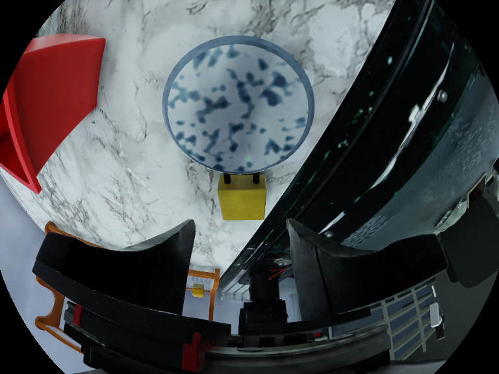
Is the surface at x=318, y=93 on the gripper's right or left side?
right

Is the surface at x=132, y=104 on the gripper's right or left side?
left

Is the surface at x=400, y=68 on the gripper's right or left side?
right

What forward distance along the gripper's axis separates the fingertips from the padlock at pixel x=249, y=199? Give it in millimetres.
26 millimetres

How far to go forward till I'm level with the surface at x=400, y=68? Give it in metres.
0.061 metres

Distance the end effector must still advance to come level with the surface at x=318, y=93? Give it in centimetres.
5.0 centimetres

